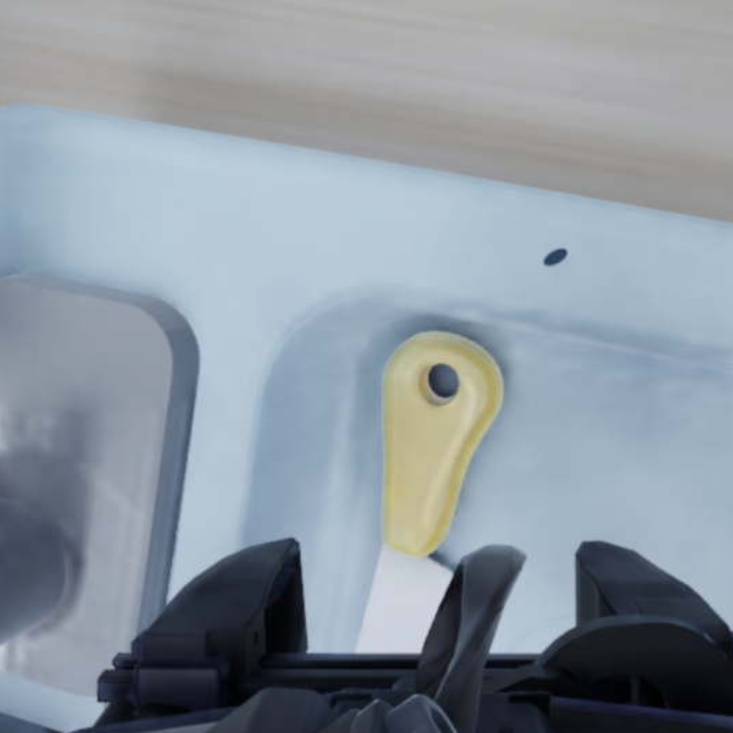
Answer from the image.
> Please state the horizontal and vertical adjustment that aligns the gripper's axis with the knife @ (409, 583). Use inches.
0.3 to the left, then 0.7 down
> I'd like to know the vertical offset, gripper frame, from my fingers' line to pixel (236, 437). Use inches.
1.1 up
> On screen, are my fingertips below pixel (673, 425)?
yes
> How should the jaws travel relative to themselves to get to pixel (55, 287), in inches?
3.1 to the left, then 2.4 up, then 0.5 forward
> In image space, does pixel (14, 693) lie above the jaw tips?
no
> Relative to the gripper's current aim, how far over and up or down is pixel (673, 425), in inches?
2.3 to the right, then 1.0 up
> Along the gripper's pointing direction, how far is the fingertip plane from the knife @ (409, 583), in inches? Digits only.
2.4
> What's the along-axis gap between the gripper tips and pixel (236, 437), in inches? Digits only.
0.6
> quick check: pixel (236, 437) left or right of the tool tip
left
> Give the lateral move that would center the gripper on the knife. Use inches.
0.3 to the left
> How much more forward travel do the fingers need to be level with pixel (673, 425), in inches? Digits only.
2.0
